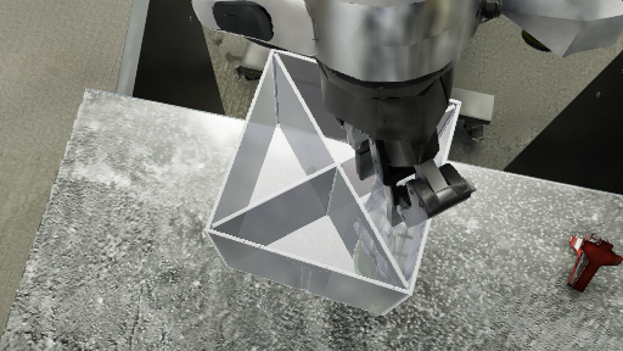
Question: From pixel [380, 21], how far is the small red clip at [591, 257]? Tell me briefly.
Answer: As the crow flies, pixel [380, 21] to the small red clip at [591, 257] is 40.9cm.

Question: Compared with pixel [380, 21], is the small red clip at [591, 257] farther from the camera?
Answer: Yes.

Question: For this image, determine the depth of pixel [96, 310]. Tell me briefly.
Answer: From where the picture was taken, pixel [96, 310] is about 57.6cm away.

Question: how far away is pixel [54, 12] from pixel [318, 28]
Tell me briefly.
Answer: The 3D distance between pixel [318, 28] and pixel [54, 12] comes to 156.8cm.

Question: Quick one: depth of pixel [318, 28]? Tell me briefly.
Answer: The range from the camera to pixel [318, 28] is 27.0cm.

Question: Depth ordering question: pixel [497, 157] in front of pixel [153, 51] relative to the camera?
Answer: No.

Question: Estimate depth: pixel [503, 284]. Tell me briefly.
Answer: Looking through the camera, pixel [503, 284] is about 59.2cm away.

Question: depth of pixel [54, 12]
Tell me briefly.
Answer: The camera is separated from pixel [54, 12] by 164.3cm.

